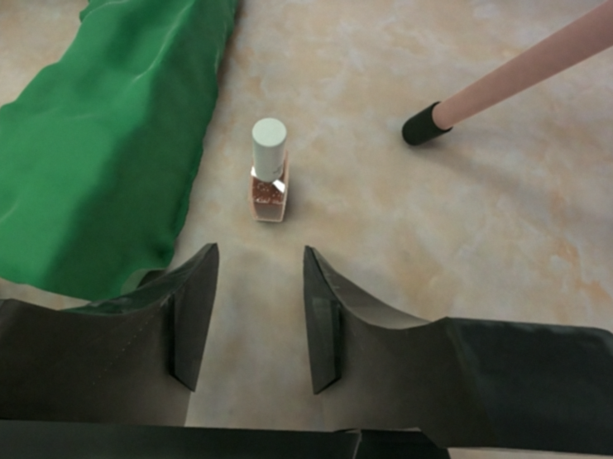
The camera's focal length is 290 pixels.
To line up with the pink music stand located at (530, 70), the gripper must shift right.
The surface at (546, 30) lies to the gripper's right.
To bring the tool in line with the surface at (404, 175), nudge it right.
